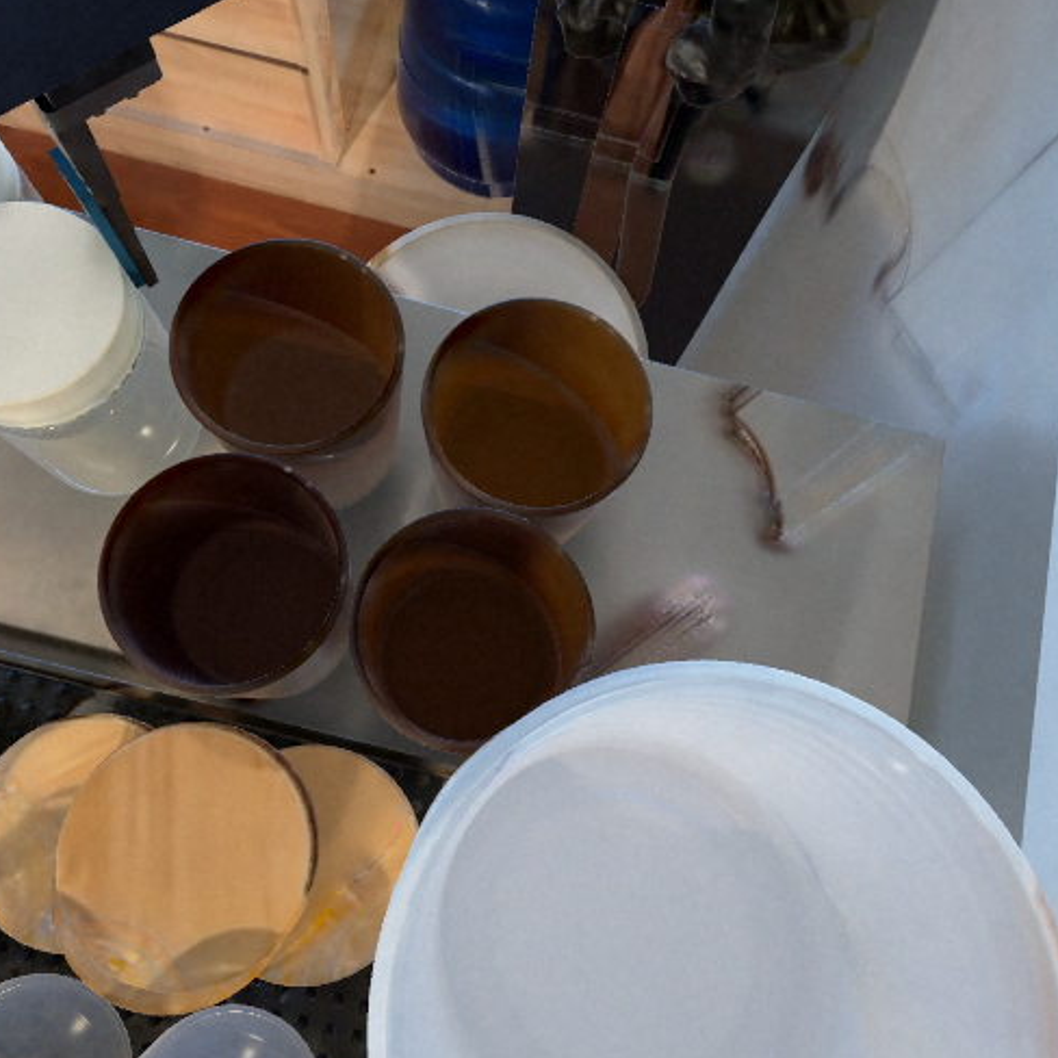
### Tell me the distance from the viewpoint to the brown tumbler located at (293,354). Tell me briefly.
14 inches.

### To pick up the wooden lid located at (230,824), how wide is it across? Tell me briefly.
Close to 3 inches.

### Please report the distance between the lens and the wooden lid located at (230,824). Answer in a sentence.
That's 11 inches.

